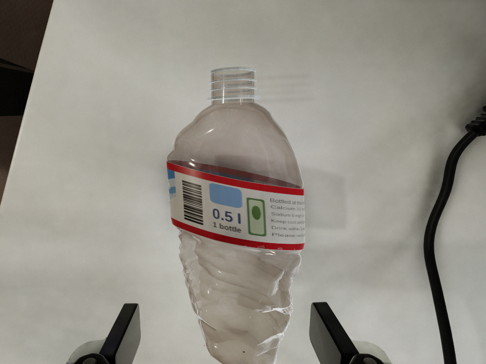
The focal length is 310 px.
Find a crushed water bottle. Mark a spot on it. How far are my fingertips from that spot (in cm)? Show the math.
Where the fingertips would meet: at (223, 303), depth ~ 17.0 cm
Crushed water bottle: at (241, 255), depth ~ 17.8 cm
Forward = object depth - fingertip depth = 17.8 - 17.0 = 0.8 cm
Right of the fingertips ~ 1.0 cm
Down from the fingertips ~ -2.4 cm
Total distance = sqrt(forward**2 + right**2 + down**2) = sqrt(0.8**2 + 1.0**2 + (-2.4)**2) = 2.7 cm
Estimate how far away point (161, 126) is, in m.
0.21
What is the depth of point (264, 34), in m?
0.20
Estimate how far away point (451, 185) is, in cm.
20.6
